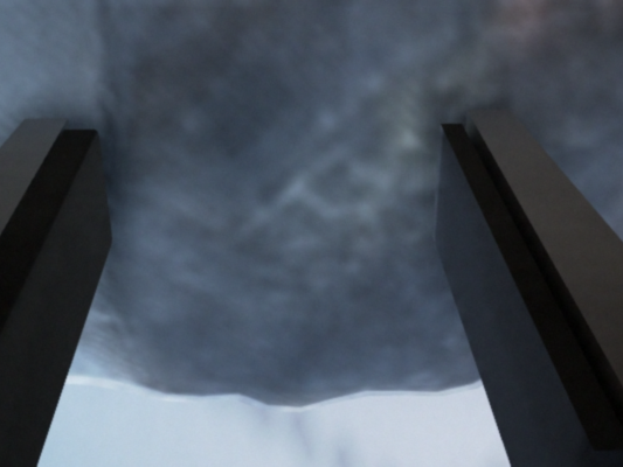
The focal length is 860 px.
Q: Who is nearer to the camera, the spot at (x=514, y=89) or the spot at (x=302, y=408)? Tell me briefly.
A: The spot at (x=514, y=89).
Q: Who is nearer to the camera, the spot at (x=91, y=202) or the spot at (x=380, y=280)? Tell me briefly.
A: The spot at (x=91, y=202).
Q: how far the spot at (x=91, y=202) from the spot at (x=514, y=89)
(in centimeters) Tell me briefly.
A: Close to 4.4 cm.
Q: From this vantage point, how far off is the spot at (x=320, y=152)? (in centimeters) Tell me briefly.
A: Its depth is about 9.0 cm.
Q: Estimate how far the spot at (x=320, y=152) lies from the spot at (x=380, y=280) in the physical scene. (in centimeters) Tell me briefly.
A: I'd say 2.1 cm.
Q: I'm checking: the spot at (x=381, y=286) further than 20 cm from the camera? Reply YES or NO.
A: NO
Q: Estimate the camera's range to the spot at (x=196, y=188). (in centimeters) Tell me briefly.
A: 9.1 cm, roughly.
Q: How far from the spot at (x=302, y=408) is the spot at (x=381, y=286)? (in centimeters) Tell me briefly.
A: Around 2.8 cm.
